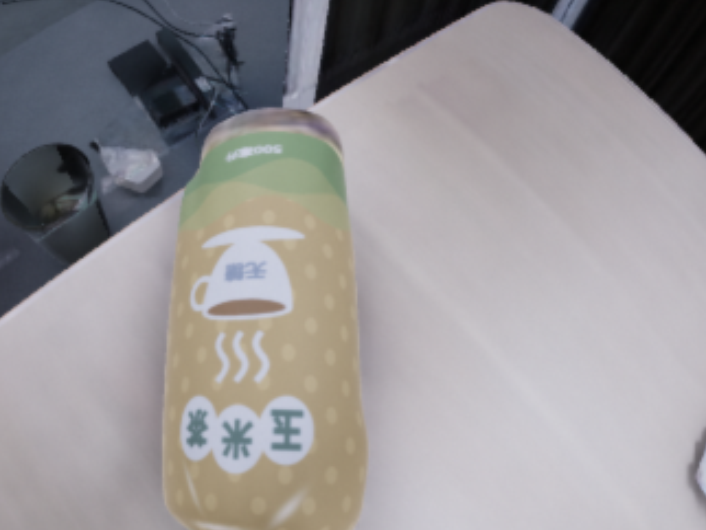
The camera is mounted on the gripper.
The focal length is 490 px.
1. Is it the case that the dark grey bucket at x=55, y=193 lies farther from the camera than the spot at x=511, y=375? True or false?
true
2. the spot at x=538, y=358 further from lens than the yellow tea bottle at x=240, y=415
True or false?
true
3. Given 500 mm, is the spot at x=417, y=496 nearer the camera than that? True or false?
true
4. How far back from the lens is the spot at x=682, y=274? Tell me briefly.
263 mm.
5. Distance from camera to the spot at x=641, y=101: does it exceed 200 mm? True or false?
true
